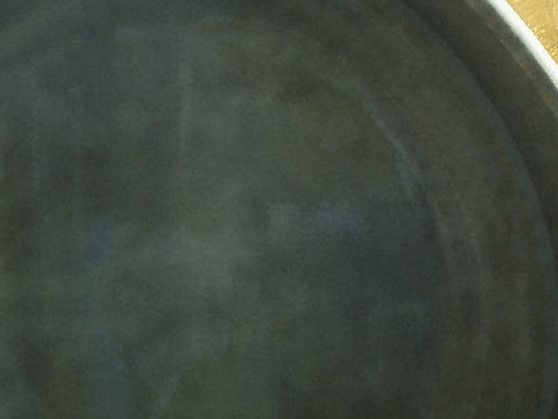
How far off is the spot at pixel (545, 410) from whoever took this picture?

Approximately 20.6 centimetres.

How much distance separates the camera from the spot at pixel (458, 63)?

Approximately 19.6 centimetres.

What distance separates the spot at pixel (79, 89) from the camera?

Approximately 22.0 centimetres.

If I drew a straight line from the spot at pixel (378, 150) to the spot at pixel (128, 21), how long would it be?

Approximately 4.7 centimetres.

